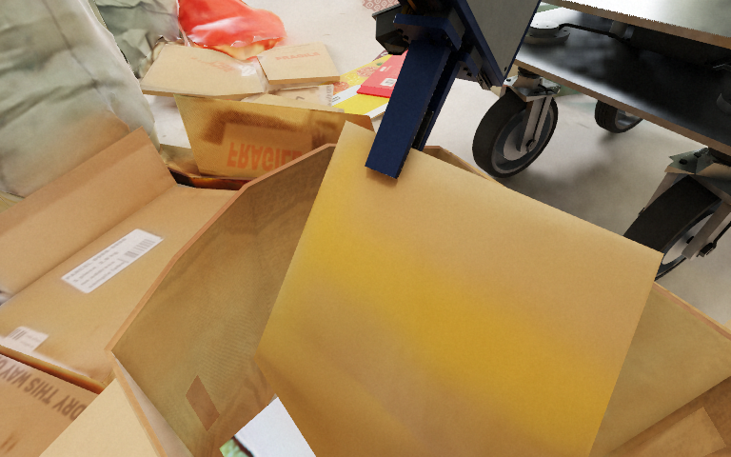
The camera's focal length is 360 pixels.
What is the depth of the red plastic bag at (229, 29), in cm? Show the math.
Physical span ≈ 40.9 cm
Edge pixels: (182, 29), (284, 29)
Span in the image = 284 - 182 = 102 px
Depth = focal length · physical span / span in the image = 360 · 40.9 / 102 = 144.4 cm
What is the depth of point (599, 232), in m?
0.180
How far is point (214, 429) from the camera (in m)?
0.374
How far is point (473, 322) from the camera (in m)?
0.208
